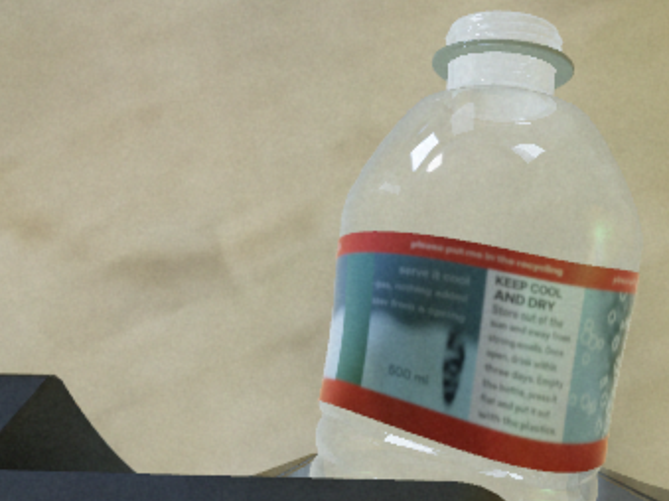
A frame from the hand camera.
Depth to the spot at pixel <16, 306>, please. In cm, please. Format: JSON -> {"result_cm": 22.3}
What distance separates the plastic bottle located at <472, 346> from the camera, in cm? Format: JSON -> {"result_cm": 11.4}
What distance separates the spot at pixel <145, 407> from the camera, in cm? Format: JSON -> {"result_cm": 21.1}
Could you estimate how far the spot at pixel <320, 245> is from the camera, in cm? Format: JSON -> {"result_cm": 20.8}
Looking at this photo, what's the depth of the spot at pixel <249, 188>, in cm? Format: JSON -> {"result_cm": 21.5}
